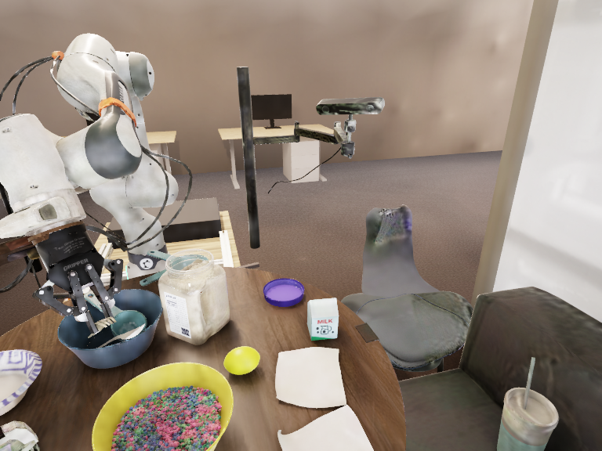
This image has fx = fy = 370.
> What is the direct line distance between the jar at <198, 281> and the yellow bowl at <108, 427>? (Unit: mm)
251 millimetres.
> Distance between the tumbler at <533, 423> and the point at <577, 336> please
(Unit: mm)
326 millimetres.
> The yellow bowl at <108, 427> closer than the point at <426, 391>? Reply YES or NO.
YES.
> Compute the depth of the tumbler at <533, 423> in camera coordinates. (Unit: mm)
1038 millimetres.
> Is it the point at <284, 360> or the point at <397, 313> that's closer to the camera?
The point at <284, 360>.
